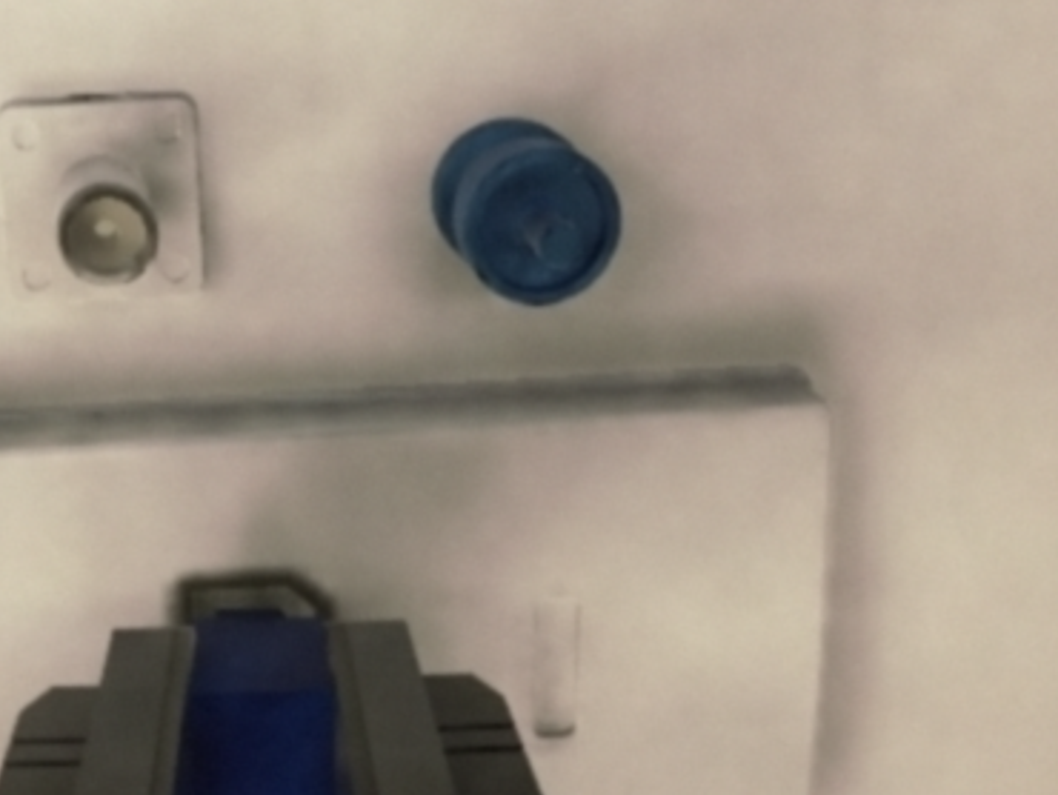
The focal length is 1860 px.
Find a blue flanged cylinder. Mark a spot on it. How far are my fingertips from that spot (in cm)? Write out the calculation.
Where the fingertips would meet: at (264, 766), depth ≈ 15.3 cm
Blue flanged cylinder: at (561, 233), depth ≈ 14.8 cm
Ahead = object depth - fingertip depth = 14.8 - 15.3 = -0.5 cm
Right of the fingertips ≈ 2.4 cm
Down from the fingertips ≈ -4.3 cm
Distance = √(ahead² + right² + down²) = √((-0.5)² + 2.4² + (-4.3)²) = 4.9 cm
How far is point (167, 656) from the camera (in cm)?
14.7
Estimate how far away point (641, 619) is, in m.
0.17
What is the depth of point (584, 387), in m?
0.17
